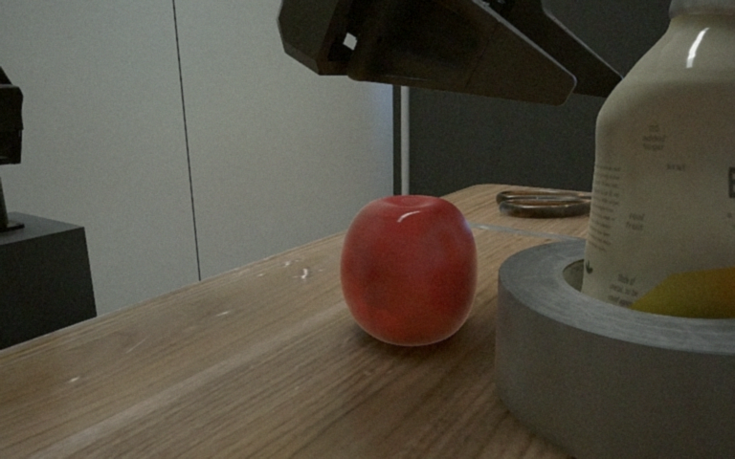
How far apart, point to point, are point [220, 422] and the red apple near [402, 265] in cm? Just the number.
10.3

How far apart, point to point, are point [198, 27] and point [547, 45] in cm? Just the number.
128.5

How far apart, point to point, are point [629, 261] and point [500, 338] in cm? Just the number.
6.0

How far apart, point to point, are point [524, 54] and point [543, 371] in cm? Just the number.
11.4

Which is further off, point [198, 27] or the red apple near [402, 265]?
point [198, 27]

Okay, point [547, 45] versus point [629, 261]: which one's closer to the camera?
point [629, 261]

